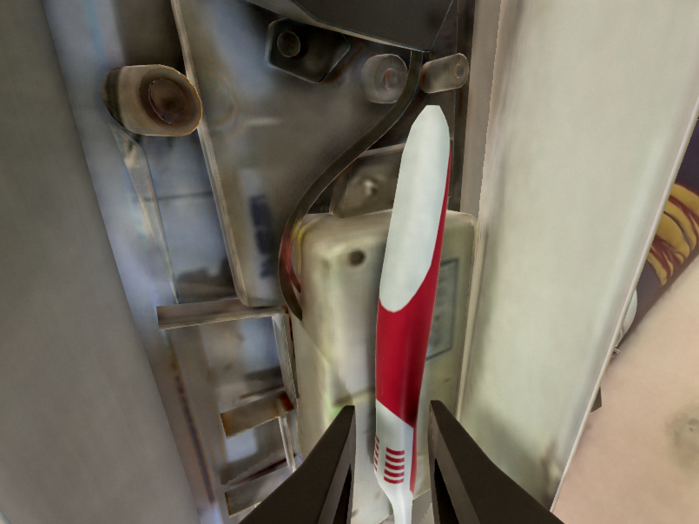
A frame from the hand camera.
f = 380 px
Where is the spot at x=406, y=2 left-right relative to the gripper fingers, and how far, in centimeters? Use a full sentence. The left/right displacement of the spot at x=406, y=2 relative to the tool tip is 0.2cm right.
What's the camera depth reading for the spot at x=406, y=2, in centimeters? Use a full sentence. The spot at x=406, y=2 has a depth from the camera of 7.4cm.
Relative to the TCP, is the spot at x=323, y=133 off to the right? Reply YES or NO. NO
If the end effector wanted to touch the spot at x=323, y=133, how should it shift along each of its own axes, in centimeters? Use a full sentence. The hand-frame displacement from the fingertips to the spot at x=323, y=133 is 2.0cm left, 7.5cm up and 3.3cm forward.
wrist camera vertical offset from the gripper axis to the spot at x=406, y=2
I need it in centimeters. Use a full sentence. Aligning the fingers with the spot at x=406, y=2, as seen in the wrist camera, takes a vertical move of 10.0cm up.
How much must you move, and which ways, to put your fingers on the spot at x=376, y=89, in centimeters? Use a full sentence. The displacement from the fingertips to the spot at x=376, y=89 in the end-effector frame is 0.5cm left, 8.7cm up and 3.4cm forward.
